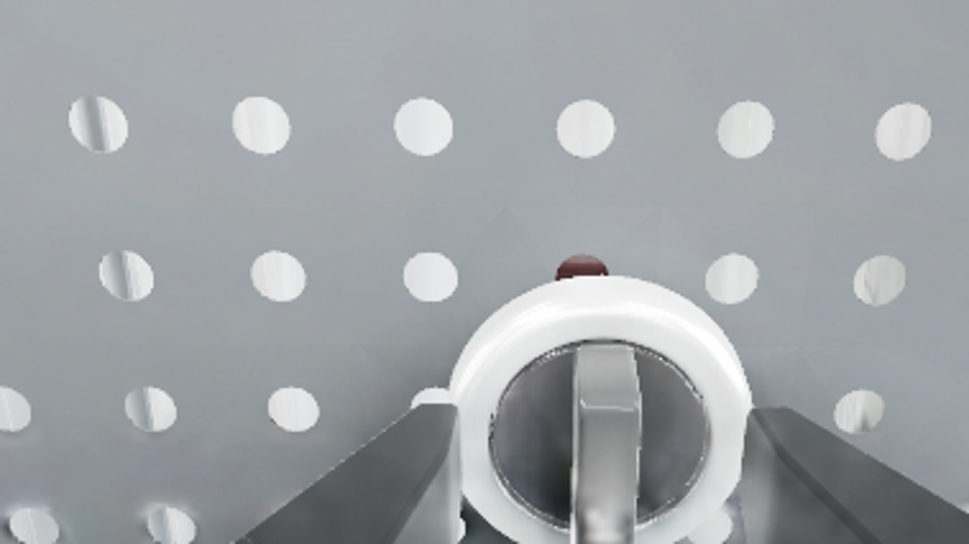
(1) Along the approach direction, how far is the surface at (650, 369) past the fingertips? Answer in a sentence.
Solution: Counting only the direction the gripper points, the surface at (650, 369) is ahead of the jaw tips by 0.5 centimeters.
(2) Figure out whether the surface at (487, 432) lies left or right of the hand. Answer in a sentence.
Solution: The surface at (487, 432) is positioned to the gripper's left.
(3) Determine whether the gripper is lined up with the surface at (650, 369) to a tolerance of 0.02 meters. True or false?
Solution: true
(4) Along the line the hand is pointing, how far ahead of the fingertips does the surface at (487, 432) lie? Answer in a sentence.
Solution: In the pointing direction, the distance still to close between the jaws and the surface at (487, 432) is 0.5 centimeters.
